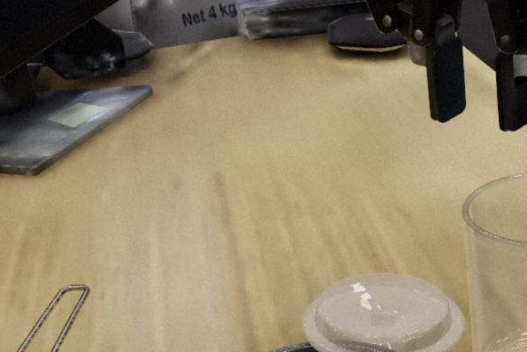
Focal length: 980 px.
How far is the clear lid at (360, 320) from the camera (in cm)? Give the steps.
Actual size ≈ 9.0 cm
Edge pixels: (302, 320), (464, 320)
Size in the image = 464 − 302 = 162 px
Distance = focal length × actual size ÷ size in the image = 980 × 9.0 ÷ 162 = 54.4 cm
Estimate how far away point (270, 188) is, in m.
0.795
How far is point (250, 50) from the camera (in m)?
1.193
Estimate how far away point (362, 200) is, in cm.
74.9
